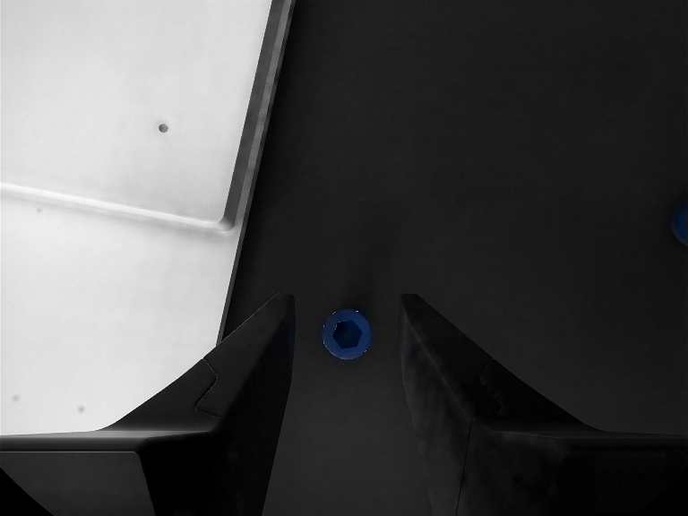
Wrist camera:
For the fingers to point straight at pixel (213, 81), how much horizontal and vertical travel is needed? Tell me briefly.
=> 3.9 centimeters to the left and 4.8 centimeters up to line up with pixel (213, 81).
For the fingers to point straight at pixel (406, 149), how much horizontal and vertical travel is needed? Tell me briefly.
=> 2.0 centimeters to the right and 2.6 centimeters up to line up with pixel (406, 149).
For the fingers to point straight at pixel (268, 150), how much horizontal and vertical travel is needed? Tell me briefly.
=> 2.6 centimeters to the left and 2.5 centimeters up to line up with pixel (268, 150).
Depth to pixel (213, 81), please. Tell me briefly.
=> Maybe 14.4 centimeters.
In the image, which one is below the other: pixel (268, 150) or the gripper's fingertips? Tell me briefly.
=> In the image, the gripper's fingertips are below pixel (268, 150).
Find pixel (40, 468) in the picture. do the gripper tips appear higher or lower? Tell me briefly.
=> The gripper tips are higher in the picture.
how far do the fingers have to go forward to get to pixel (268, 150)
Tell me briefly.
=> 5.7 centimeters from the fingertips.
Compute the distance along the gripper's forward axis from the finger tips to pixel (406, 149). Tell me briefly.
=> Approximately 5.7 centimeters.
